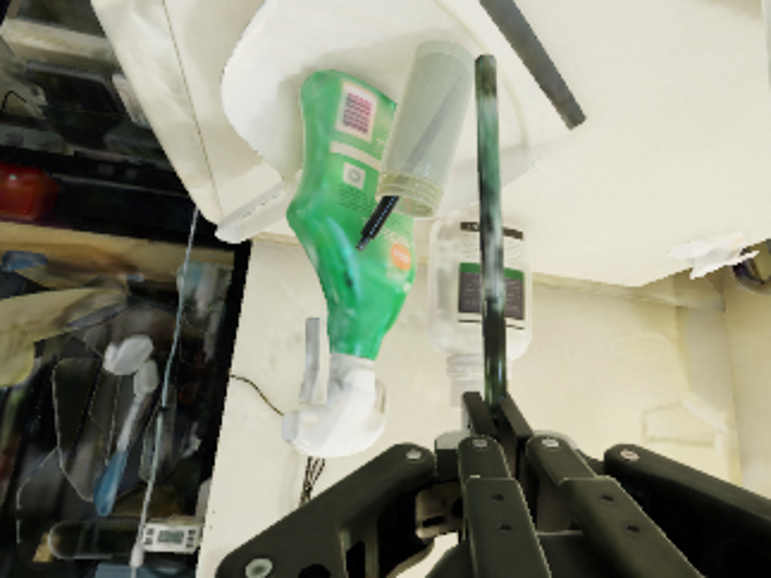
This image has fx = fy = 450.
Distance between end-effector fingertips and the white dustpan at pixel (375, 3), in inches? A rough figure will do. Just the number.
10

Distance between end-effector fingertips and the small translucent container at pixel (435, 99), in inches? A rough figure will do. Just the number.
8

